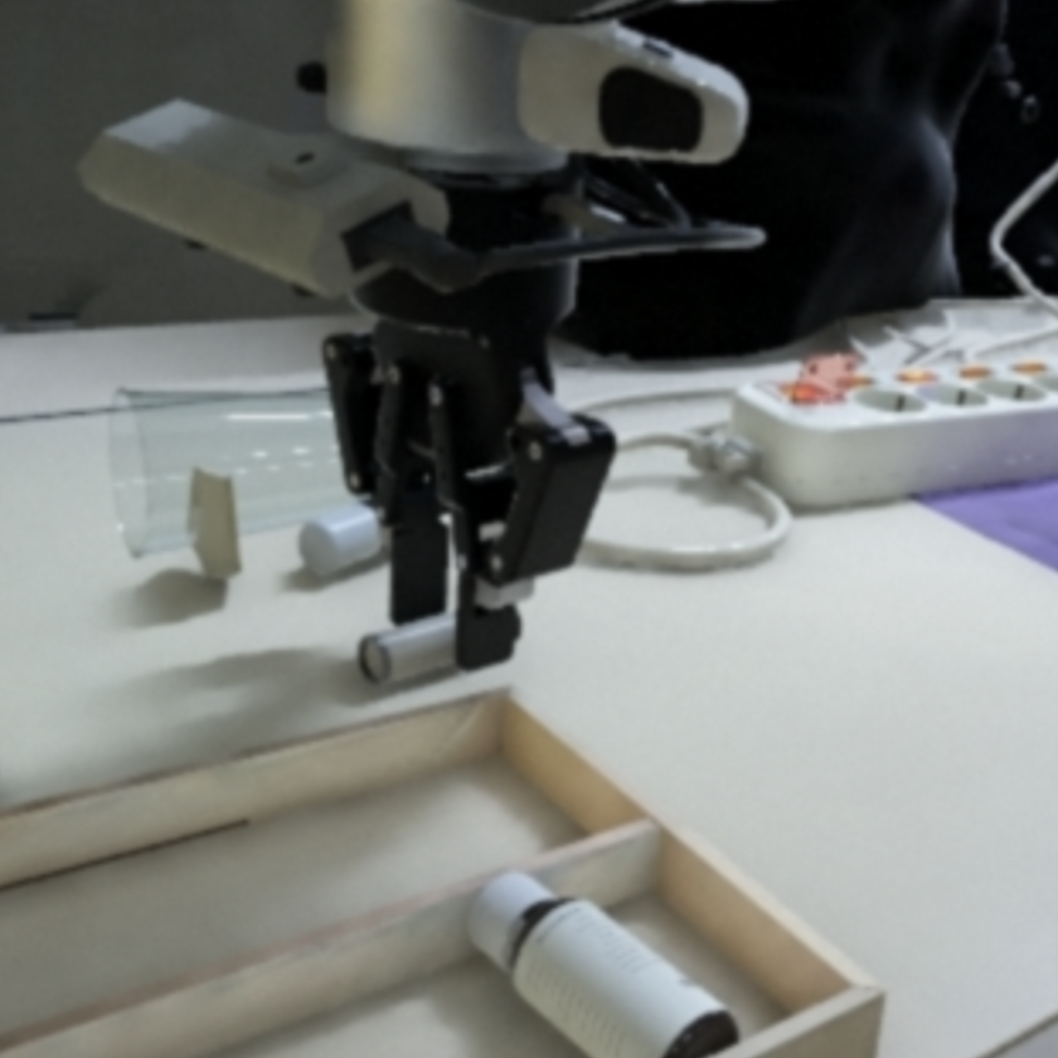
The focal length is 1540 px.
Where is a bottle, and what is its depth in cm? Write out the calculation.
Pixel: (631, 1025)
Edges: (578, 1045), (652, 949)
Size in pixels = √((652 - 578)² + (1045 - 949)²) = 121 px
Actual size ≈ 2.7 cm
Depth = focal length · actual size / size in pixels = 1540 · 2.7 / 121 = 34.4 cm
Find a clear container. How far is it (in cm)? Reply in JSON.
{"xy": [182, 440], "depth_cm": 59.5}
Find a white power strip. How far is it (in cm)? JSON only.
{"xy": [835, 447], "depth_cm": 75.0}
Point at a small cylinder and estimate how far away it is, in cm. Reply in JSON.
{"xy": [403, 654], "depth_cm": 53.8}
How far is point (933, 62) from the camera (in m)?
1.099
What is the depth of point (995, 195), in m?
1.226
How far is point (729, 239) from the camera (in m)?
0.414
